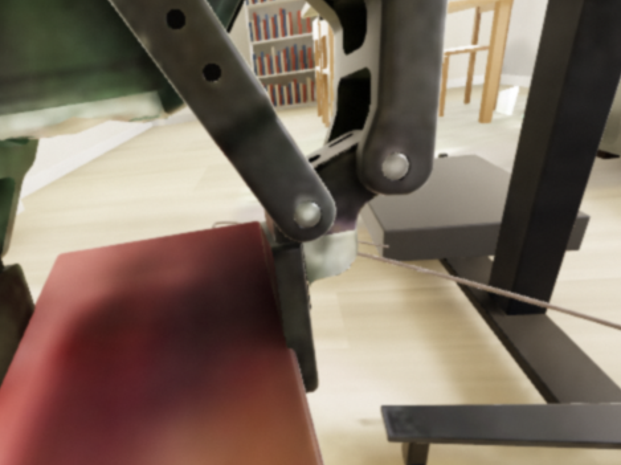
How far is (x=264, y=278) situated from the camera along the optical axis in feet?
0.282

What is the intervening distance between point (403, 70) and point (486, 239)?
889 millimetres

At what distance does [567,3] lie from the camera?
48.5 cm

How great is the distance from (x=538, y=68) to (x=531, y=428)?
1.664 feet

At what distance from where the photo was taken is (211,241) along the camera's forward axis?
94 mm

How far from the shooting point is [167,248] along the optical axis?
9.1 cm

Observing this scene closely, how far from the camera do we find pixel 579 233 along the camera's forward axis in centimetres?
88.3

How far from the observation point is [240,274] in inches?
3.39

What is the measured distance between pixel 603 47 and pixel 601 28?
2.4 cm

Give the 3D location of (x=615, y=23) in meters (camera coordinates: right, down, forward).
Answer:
(0.370, -0.274, 0.479)

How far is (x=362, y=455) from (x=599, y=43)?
0.679 m

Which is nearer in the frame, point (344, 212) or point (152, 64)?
point (152, 64)

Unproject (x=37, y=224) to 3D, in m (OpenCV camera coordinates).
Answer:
(-1.378, -0.039, 1.347)

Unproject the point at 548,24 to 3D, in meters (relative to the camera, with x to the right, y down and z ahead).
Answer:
(0.324, -0.305, 0.519)

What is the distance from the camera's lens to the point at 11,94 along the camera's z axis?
1.66 inches

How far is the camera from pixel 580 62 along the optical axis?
0.500 meters

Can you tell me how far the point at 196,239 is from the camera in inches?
3.73

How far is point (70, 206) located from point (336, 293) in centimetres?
155.4

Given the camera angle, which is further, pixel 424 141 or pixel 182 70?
pixel 424 141

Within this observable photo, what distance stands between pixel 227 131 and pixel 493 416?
593 mm
